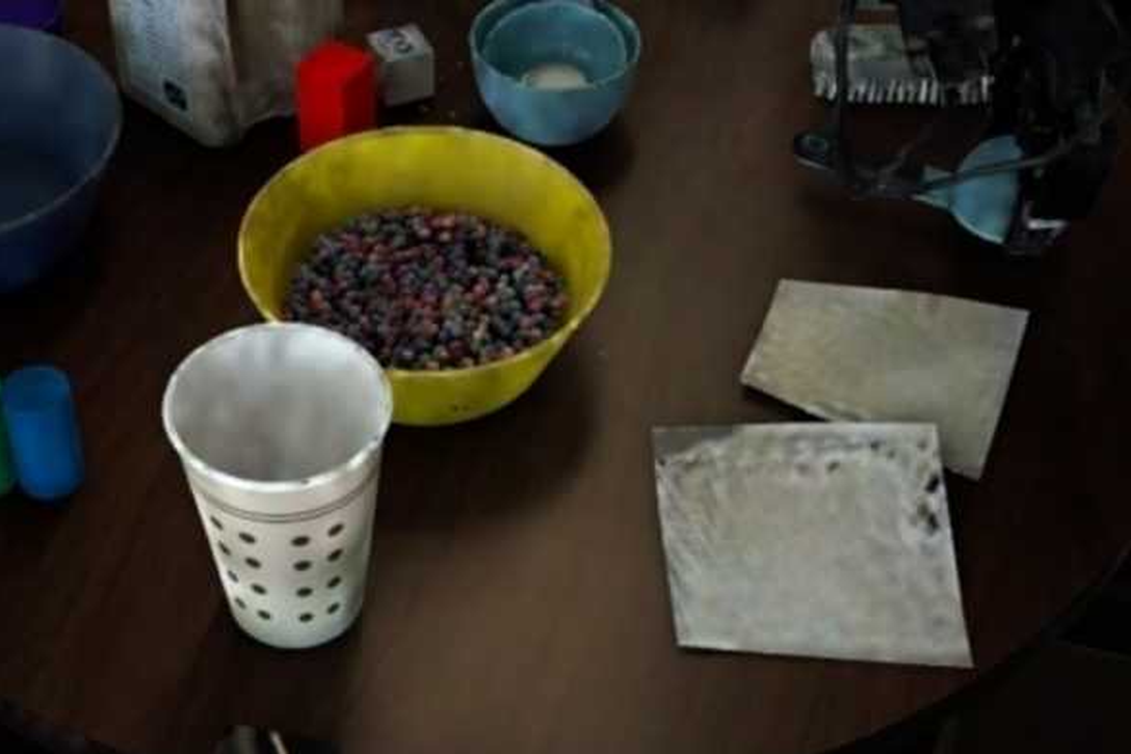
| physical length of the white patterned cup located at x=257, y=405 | 13.5cm |
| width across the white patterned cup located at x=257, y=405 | 7.8cm |
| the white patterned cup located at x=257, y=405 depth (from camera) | 80.6cm |
